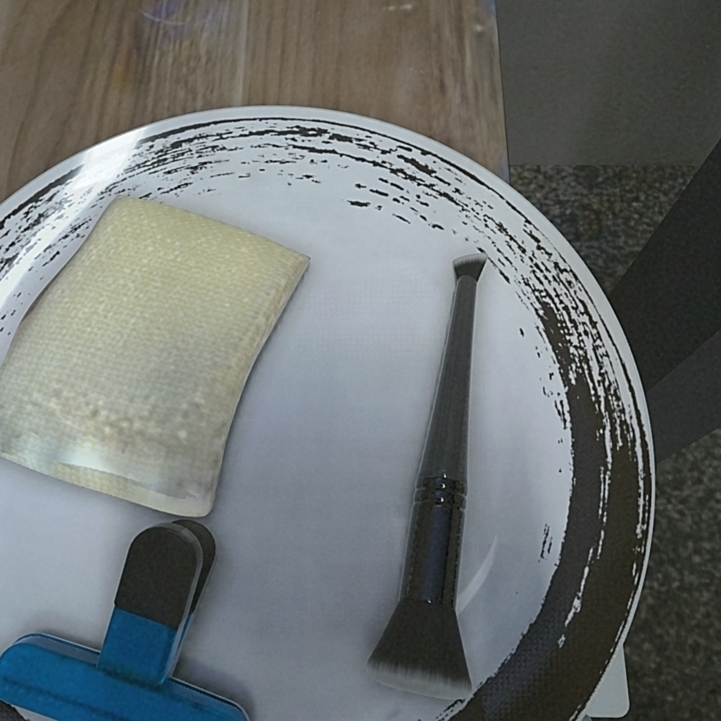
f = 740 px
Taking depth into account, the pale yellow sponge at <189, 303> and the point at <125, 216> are 0.044 meters apart.
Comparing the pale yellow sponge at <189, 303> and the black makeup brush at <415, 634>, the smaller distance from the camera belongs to the black makeup brush.
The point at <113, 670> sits 0.216 meters from the camera.
